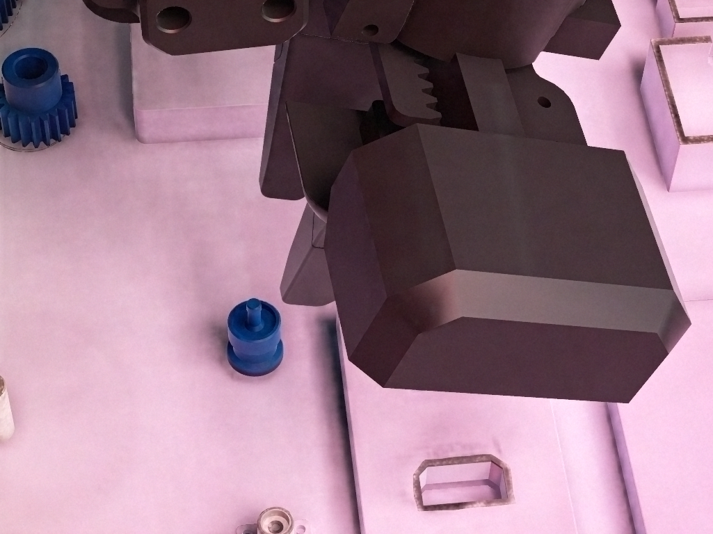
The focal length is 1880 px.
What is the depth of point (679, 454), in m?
0.45
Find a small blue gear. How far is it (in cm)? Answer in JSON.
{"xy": [30, 75], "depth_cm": 51.2}
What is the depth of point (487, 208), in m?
0.33
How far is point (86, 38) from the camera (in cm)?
54.0
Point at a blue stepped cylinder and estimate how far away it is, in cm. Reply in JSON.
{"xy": [249, 352], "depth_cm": 46.3}
